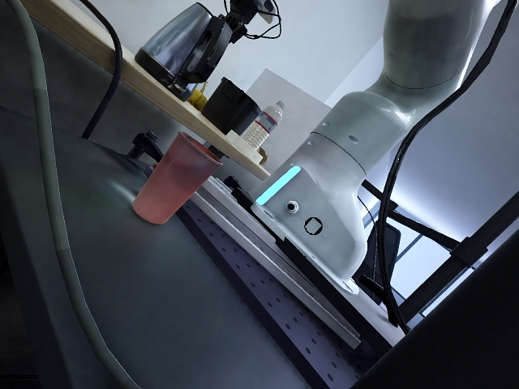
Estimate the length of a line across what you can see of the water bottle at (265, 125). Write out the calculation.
True size ≈ 6.1 cm
Opposite edges: (257, 118), (272, 131)
Apparent size = √((272 − 257)² + (131 − 118)²) = 20 px
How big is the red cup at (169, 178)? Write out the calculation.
True size ≈ 9.6 cm
Opposite edges: (136, 212), (203, 145)
Apparent size = √((203 − 136)² + (212 − 145)²) = 95 px
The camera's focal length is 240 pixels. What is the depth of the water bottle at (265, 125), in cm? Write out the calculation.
Distance from the camera = focal length × true size / apparent size = 240 × 6.1 / 20 = 73.2 cm
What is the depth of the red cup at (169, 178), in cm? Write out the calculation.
Distance from the camera = focal length × true size / apparent size = 240 × 9.6 / 95 = 24.3 cm
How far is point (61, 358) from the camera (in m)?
0.103
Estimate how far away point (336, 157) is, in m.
0.329
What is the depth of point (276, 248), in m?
0.304
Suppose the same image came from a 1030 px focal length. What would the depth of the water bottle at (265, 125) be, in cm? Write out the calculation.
Distance from the camera = focal length × true size / apparent size = 1030 × 6.1 / 20 = 314.1 cm
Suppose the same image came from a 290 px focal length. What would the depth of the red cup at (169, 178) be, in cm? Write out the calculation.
Distance from the camera = focal length × true size / apparent size = 290 × 9.6 / 95 = 29.3 cm
